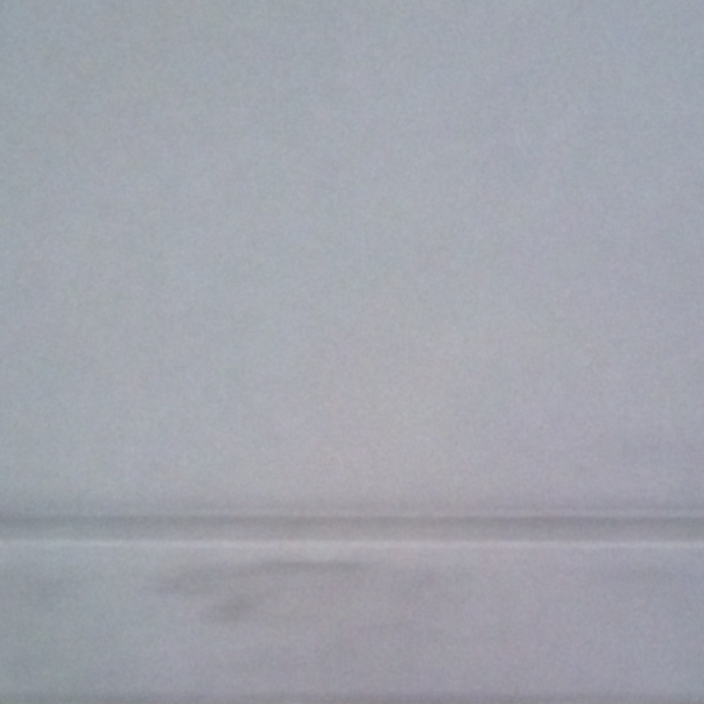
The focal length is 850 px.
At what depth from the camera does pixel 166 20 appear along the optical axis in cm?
12.3

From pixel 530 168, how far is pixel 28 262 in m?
0.07

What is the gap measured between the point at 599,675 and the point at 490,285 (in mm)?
51

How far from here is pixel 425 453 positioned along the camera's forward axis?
108 millimetres

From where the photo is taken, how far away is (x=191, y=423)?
11.1 cm

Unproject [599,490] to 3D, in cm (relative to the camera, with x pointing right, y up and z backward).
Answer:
(3.2, -1.8, -10.6)

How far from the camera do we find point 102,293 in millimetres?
115

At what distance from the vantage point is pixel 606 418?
0.355 ft

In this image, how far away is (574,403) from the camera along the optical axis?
109mm

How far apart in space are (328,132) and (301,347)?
0.03 m

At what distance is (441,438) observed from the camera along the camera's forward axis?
0.11 metres

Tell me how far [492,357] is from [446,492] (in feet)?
0.06

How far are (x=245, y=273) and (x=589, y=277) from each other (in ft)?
0.15

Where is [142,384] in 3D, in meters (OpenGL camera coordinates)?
(-0.027, -0.004, -0.112)

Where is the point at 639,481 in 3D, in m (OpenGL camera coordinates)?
(0.037, -0.017, -0.106)

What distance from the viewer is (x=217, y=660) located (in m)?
0.10

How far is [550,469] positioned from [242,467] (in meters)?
0.04

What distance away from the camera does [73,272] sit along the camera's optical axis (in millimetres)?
116
